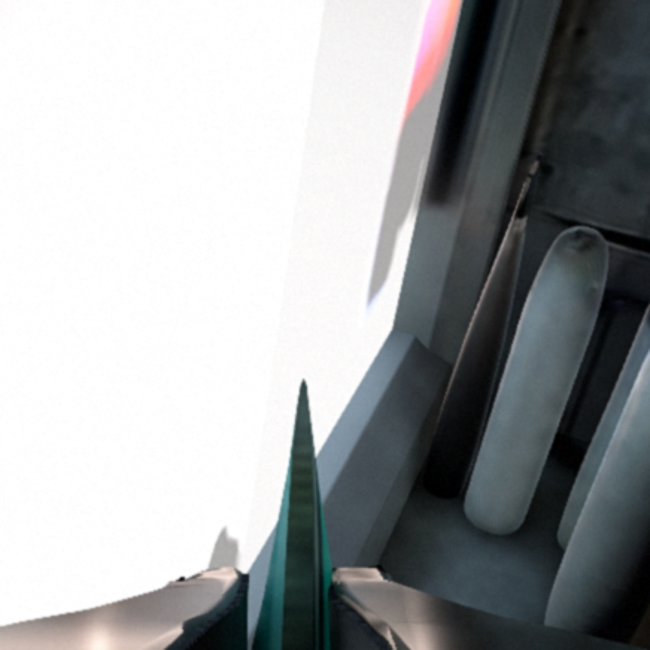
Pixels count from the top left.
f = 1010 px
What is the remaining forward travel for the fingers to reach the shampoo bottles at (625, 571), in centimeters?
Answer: In the pointing direction, the distance still to close between the jaws and the shampoo bottles at (625, 571) is 34.8 cm.
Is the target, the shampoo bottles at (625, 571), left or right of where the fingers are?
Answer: In the photo, the shampoo bottles at (625, 571) is found to the right of the gripper.
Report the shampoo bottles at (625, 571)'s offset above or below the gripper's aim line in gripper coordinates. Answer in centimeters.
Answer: The up/down move of the end effector in its own frame that lines it up with the shampoo bottles at (625, 571) is 15.6 cm down.
